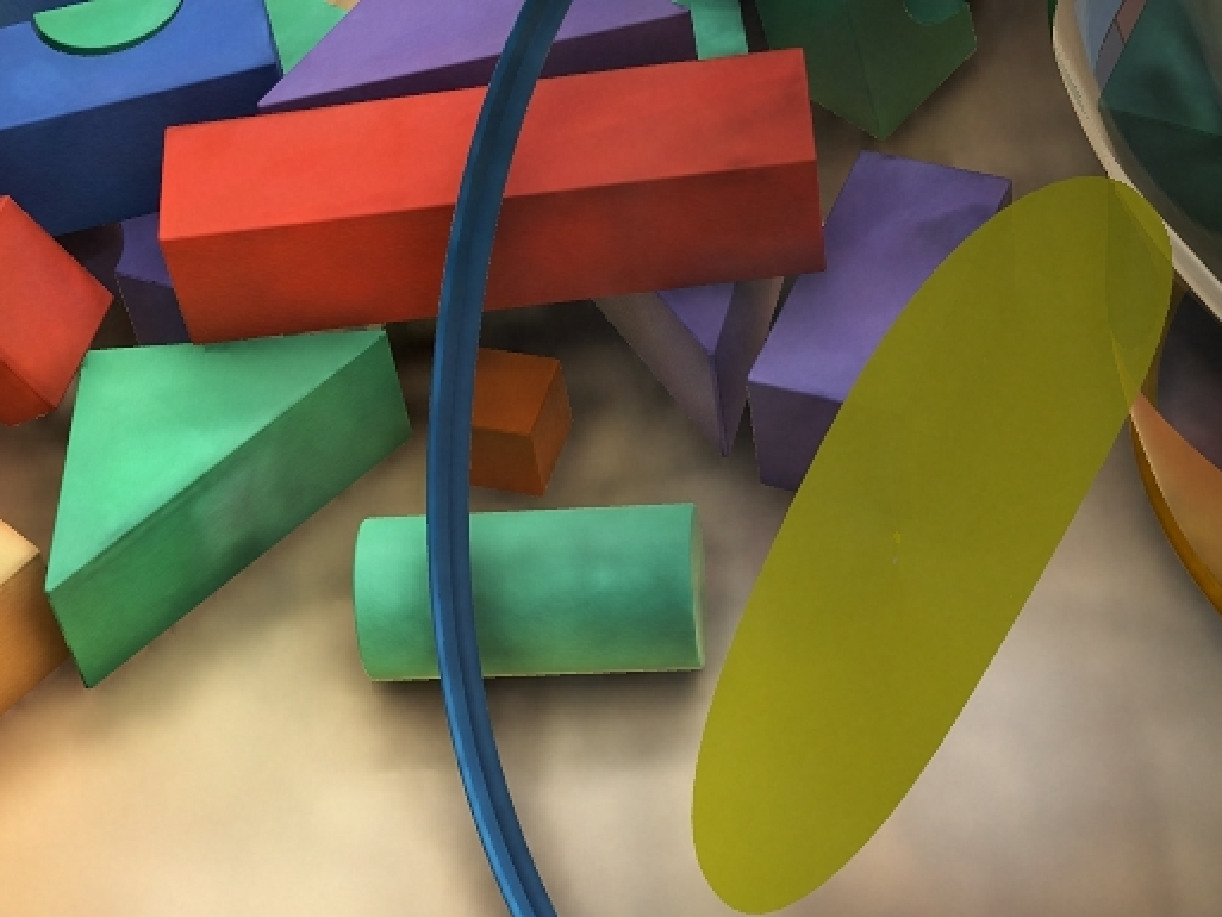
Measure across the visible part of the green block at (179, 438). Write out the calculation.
Actual size: about 6.0 cm
Endpoints: (110, 350), (267, 550)
Size in pixels = sqrt((267 - 110)^2 + (550 - 350)^2) = 254 px
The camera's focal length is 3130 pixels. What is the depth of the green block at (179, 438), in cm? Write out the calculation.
Depth = focal length * actual size / size in pixels = 3130 * 6.0 / 254 = 73.9 cm
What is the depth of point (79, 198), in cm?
76.0
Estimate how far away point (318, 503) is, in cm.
74.7
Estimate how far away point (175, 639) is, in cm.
73.3
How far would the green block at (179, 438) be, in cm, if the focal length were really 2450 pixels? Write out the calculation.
Depth = focal length * actual size / size in pixels = 2450 * 6.0 / 254 = 57.9 cm
